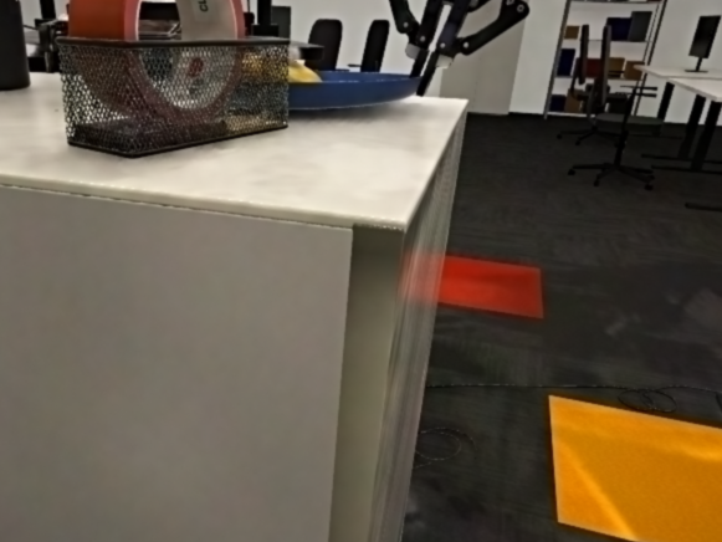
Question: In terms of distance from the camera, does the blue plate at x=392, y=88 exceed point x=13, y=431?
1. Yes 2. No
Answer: 1.

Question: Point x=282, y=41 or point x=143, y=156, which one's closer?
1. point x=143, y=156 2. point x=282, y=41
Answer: 1.

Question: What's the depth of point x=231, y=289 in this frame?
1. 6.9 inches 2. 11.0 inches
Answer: 2.

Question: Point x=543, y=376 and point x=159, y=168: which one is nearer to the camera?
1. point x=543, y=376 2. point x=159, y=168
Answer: 2.

